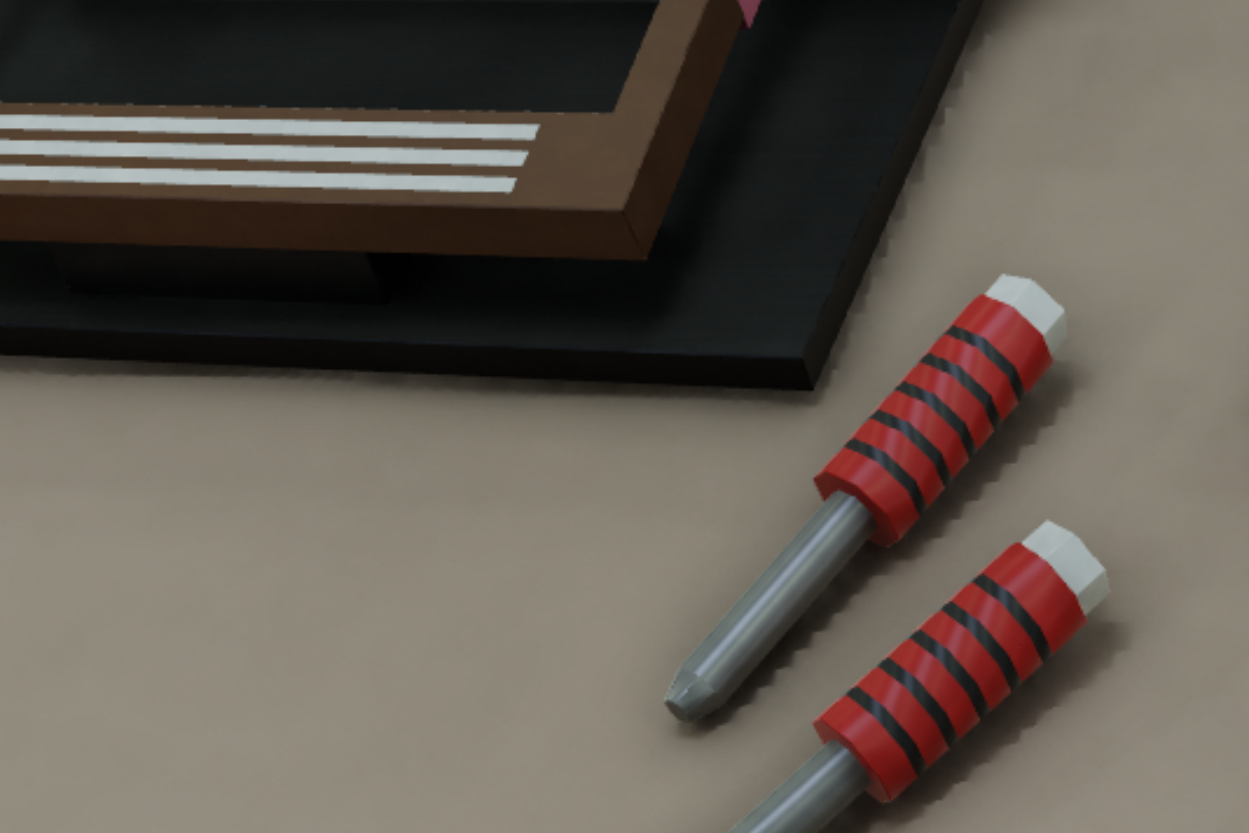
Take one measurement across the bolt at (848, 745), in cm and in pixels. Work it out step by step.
Real span ~ 1.5 cm
Edges: (821, 715), (895, 797)
Span in the image = sqrt((895 - 821)**2 + (797 - 715)**2) = 110 px
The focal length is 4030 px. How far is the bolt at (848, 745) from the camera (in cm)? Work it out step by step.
Depth = focal length * real span / span in the image = 4030 * 1.5 / 110 = 55.0 cm
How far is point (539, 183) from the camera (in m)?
0.62
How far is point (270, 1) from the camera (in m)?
0.72
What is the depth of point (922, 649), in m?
0.56
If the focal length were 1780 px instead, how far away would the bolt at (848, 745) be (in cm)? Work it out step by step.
Depth = focal length * real span / span in the image = 1780 * 1.5 / 110 = 24.3 cm
